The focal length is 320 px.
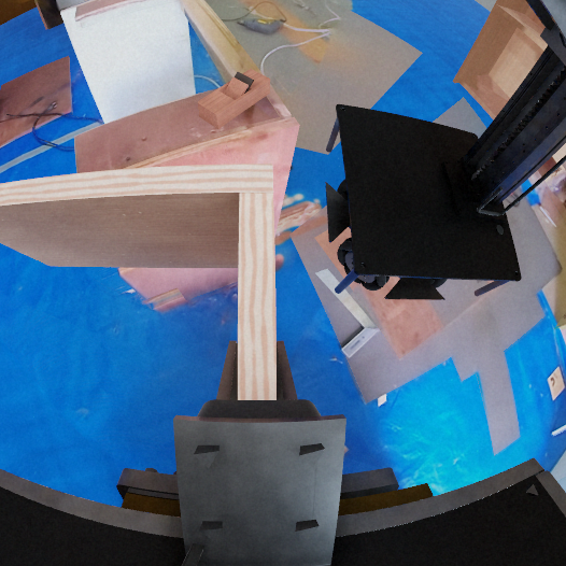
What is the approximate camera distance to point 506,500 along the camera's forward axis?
5.4 cm

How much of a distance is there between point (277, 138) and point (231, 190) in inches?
12.62

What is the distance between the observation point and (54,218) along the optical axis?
147 mm

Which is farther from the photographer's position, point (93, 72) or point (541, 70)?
point (93, 72)

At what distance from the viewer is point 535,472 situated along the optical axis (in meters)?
0.059

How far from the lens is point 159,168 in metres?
0.132

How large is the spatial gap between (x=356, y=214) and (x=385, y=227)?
0.237 feet

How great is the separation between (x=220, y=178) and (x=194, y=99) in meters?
0.359

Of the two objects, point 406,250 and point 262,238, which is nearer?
point 262,238

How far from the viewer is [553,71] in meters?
0.376

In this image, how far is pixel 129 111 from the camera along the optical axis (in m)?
0.948

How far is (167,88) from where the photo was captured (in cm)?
94.3

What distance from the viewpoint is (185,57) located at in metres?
0.854

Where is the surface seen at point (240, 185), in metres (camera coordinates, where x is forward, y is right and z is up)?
(0.134, -0.018, 0.042)

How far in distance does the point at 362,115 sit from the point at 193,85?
25.65 inches

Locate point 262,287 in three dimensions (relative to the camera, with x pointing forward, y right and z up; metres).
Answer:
(0.126, -0.008, -0.002)

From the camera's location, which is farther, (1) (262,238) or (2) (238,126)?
(2) (238,126)
